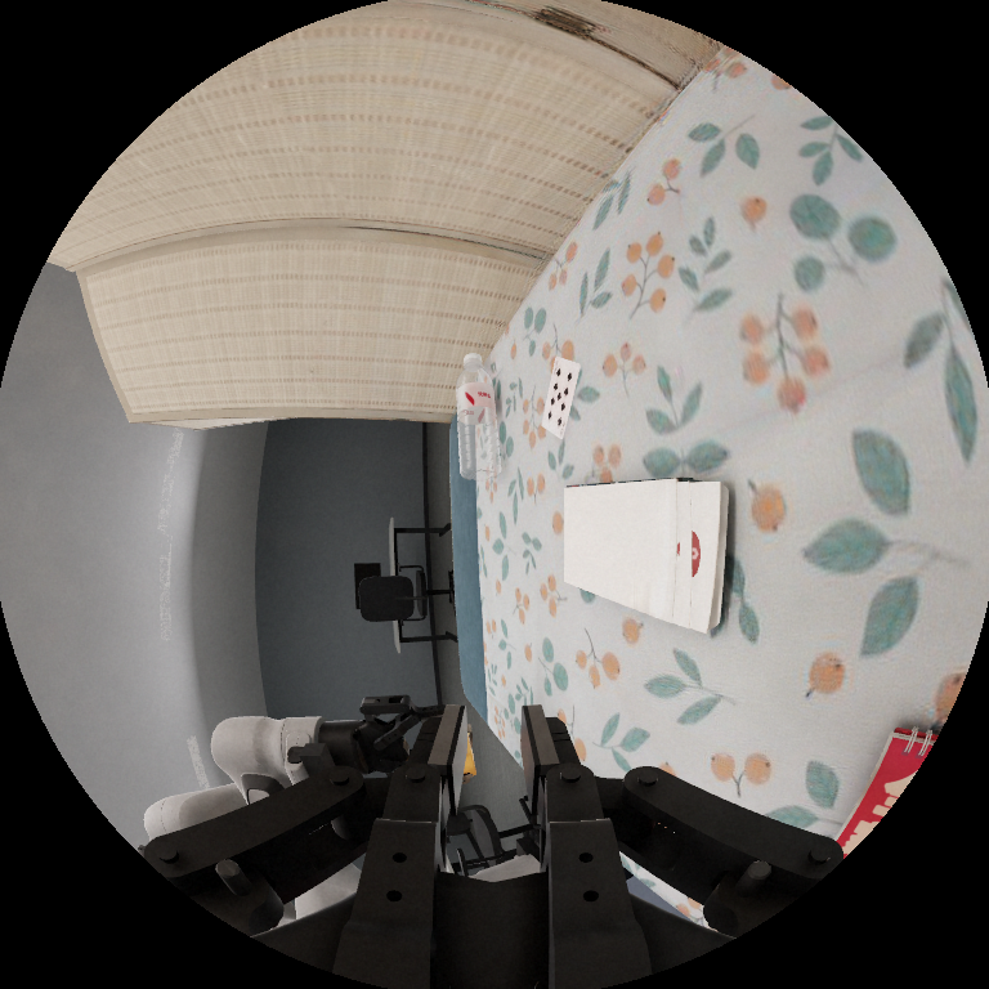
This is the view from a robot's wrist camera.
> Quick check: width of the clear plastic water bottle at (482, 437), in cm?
approx. 6 cm
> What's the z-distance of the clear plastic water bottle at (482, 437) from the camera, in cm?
approx. 51 cm
